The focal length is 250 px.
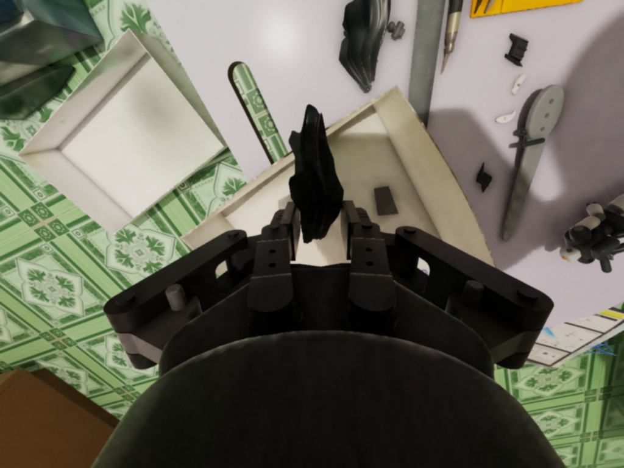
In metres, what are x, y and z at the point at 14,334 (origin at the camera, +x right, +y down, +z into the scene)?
(-0.911, 0.308, 0.778)

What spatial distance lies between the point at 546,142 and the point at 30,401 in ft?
4.468

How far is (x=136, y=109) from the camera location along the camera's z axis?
473 millimetres

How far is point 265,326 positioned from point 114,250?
2.415ft

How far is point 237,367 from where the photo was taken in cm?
3.0

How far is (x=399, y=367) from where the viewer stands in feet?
0.095

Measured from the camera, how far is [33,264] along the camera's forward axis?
0.650m

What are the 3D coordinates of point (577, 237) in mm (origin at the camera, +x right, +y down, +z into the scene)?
(261, 3, 249)

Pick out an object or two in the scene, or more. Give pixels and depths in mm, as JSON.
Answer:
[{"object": "empty white box lid", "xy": [94, 163], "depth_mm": 522}]

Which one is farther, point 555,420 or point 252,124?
point 555,420

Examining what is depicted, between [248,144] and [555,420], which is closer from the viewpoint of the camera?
[248,144]

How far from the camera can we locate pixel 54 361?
83.8 centimetres

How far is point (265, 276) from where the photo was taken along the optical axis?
74 millimetres

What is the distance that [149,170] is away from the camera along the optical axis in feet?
1.730

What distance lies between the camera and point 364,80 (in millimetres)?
218

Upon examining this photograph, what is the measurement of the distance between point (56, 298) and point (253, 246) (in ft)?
3.018

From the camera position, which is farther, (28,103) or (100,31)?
(28,103)

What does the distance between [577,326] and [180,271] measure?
2.671 feet
